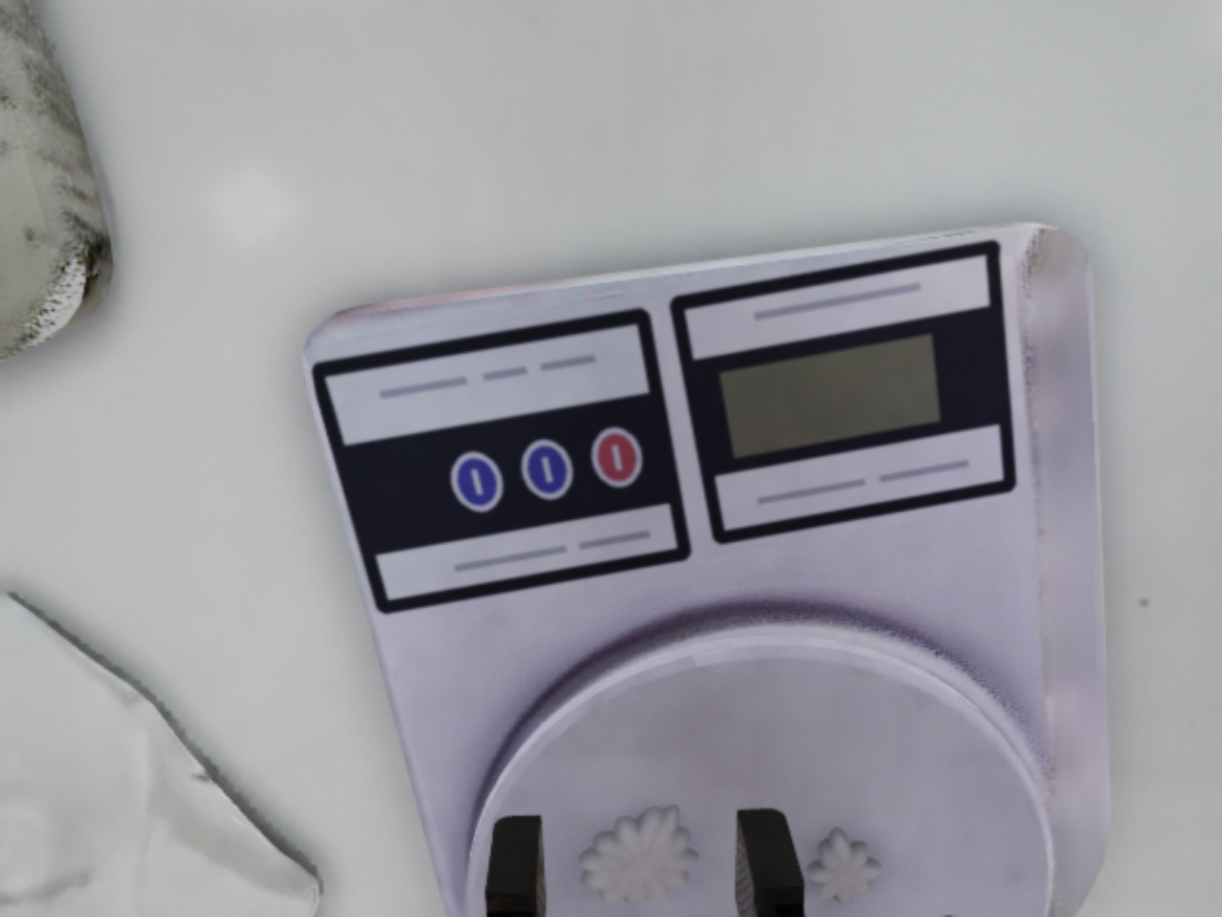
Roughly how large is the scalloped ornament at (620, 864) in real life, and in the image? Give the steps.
Real size ≈ 2.7 cm
Endpoints: (580, 878), (689, 841)
Size in pixels = √((689 − 580)² + (878 − 841)²) = 115 px
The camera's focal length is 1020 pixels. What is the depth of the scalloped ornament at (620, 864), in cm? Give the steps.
Depth = focal length × real size ÷ size in pixels = 1020 × 2.7 ÷ 115 = 23.9 cm
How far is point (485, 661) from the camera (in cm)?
23.6
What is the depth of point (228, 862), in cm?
25.9
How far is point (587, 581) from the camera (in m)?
0.23
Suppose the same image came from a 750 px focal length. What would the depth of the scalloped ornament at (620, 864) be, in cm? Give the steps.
Depth = focal length × real size ÷ size in pixels = 750 × 2.7 ÷ 115 = 17.6 cm
